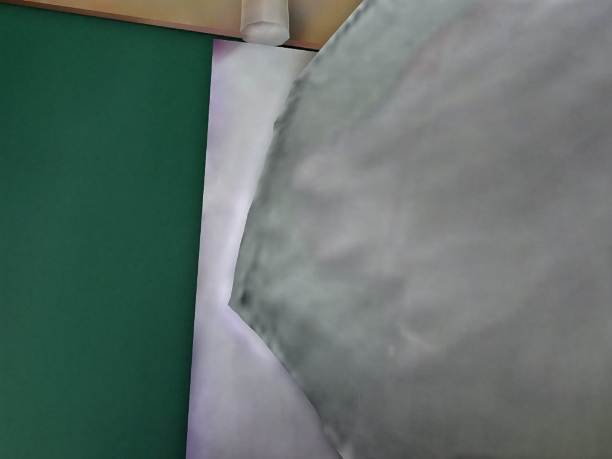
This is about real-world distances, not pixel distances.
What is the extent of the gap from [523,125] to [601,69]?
1.9 cm

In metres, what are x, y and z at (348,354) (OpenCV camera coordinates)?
(0.007, 0.021, 0.113)

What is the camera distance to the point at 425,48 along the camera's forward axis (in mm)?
145

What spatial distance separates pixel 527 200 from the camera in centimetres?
11.2

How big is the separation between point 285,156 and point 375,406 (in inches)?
2.06

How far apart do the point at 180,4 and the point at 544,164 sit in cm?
10.3

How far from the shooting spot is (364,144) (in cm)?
13.3

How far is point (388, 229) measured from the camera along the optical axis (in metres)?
0.117

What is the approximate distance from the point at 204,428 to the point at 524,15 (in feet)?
0.348

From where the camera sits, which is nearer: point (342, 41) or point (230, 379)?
point (230, 379)

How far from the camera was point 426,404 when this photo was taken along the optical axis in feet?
0.356

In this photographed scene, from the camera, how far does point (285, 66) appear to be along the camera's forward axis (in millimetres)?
152

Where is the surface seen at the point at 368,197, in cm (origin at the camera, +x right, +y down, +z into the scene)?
(1.1, -0.6, 12.3)

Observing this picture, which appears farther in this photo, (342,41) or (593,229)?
(342,41)

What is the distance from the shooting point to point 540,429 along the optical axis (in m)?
0.106

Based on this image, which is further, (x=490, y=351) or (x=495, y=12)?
(x=495, y=12)

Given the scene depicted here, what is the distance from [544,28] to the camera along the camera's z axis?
0.139 meters
